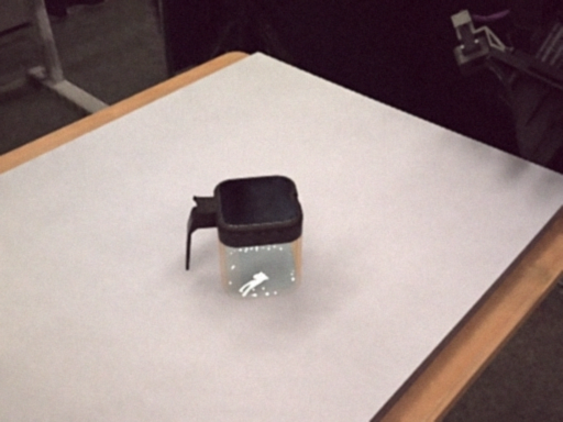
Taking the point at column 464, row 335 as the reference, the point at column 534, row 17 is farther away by 0.183 m.
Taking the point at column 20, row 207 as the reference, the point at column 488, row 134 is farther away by 1.136 m.
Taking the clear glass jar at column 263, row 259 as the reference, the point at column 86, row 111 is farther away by 1.564 m.
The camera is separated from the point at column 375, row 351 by 0.566 m.
